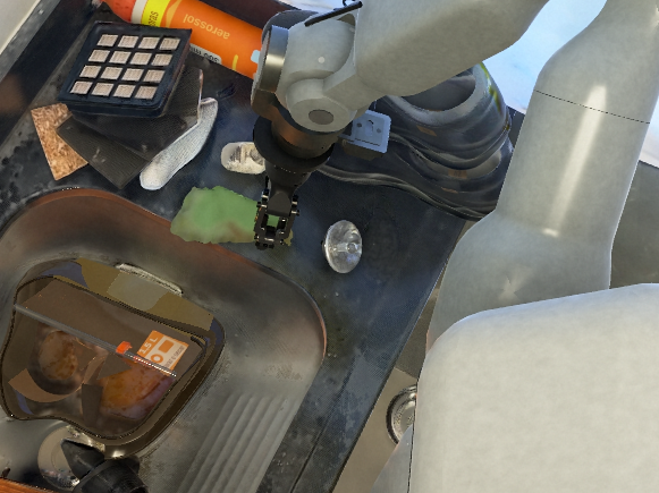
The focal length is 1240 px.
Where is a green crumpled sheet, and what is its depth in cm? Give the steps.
Location: (200, 206)
Opposite edges: (213, 188), (213, 243)
Size in pixels = 243 - 188 = 55 px
Actual size ≈ 6.4 cm
Distance = focal length × actual size / size in pixels = 1240 × 6.4 / 55 = 144.3 cm
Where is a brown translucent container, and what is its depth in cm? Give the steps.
Location: (90, 326)
Opposite edges: (10, 313), (192, 395)
Size in pixels = √((192 - 10)² + (395 - 313)²) = 200 px
Actual size ≈ 24.2 cm
Distance = focal length × actual size / size in pixels = 1240 × 24.2 / 200 = 150.0 cm
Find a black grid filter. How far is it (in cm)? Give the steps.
Location: (108, 83)
Opposite edges: (73, 64), (179, 74)
Size in pixels = √((179 - 73)² + (74 - 64)²) = 106 px
Actual size ≈ 11.8 cm
Distance = focal length × actual size / size in pixels = 1240 × 11.8 / 106 = 138.0 cm
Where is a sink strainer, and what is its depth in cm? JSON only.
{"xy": [345, 244], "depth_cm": 137.4}
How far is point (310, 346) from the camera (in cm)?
143.0
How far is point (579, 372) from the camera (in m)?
0.511
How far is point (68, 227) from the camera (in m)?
1.475
